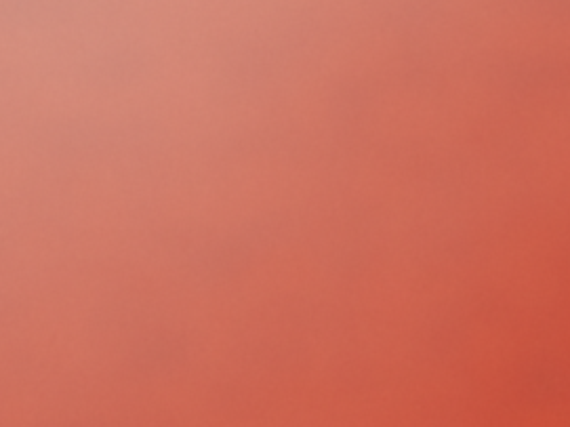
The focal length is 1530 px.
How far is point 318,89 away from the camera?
98mm

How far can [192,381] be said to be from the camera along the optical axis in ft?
0.307

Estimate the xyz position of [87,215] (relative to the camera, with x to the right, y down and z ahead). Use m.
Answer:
(-0.012, 0.000, 0.096)

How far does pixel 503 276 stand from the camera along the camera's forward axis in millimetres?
95

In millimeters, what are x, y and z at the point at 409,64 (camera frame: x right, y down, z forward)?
(8, -9, 99)

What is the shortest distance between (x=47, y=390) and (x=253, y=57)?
0.98 inches

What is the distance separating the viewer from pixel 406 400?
93 mm

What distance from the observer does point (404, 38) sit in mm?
99

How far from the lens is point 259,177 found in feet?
0.317

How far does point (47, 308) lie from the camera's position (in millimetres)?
94

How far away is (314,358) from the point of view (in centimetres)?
9.4

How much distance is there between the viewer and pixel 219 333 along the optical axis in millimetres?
94

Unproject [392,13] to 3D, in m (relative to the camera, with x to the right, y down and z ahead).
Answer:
(0.007, -0.013, 0.100)
